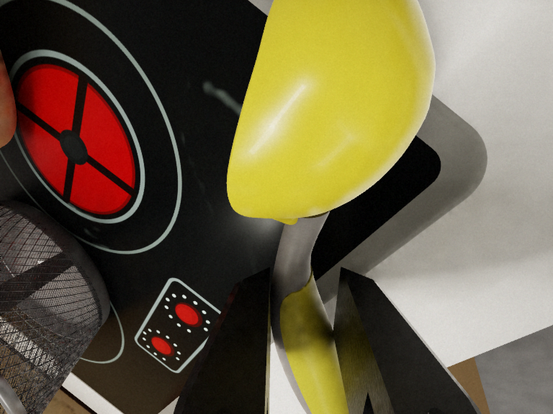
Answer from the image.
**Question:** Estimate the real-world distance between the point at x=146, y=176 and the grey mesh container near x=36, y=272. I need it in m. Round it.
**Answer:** ~0.06 meters

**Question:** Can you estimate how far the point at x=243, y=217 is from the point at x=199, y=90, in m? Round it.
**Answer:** ~0.04 meters

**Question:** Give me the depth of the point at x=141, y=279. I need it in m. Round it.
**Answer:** ~0.14 meters

